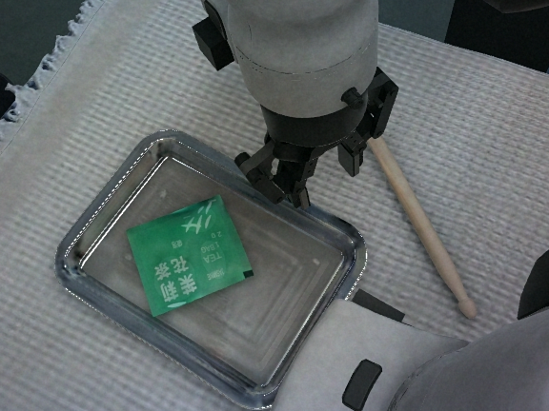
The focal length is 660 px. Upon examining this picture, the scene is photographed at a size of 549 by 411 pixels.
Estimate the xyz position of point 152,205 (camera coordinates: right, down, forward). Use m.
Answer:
(-0.122, 0.000, 0.652)

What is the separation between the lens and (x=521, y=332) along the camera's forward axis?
6.94 inches

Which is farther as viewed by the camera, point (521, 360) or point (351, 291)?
point (351, 291)

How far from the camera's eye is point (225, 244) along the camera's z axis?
62.2 centimetres

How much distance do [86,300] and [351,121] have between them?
0.308 metres

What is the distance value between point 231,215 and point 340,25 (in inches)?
12.63

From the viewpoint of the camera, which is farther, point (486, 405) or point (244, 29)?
point (244, 29)

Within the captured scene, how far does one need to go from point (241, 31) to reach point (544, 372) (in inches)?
10.53

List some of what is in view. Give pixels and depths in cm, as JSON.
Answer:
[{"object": "large green packet", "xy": [206, 244], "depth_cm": 62.3}, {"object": "wooden drumstick", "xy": [425, 227], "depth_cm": 60.7}]

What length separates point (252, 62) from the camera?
377mm

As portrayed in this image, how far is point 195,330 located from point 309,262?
122mm

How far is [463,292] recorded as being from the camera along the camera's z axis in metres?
0.583

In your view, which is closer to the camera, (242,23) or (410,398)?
(410,398)

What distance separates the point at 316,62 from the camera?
1.187 feet

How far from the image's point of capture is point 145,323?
0.586 metres

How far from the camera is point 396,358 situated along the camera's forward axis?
279 millimetres

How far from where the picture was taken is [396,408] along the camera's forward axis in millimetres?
259

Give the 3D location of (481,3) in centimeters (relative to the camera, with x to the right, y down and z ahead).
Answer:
(25.9, -25.3, 83.1)
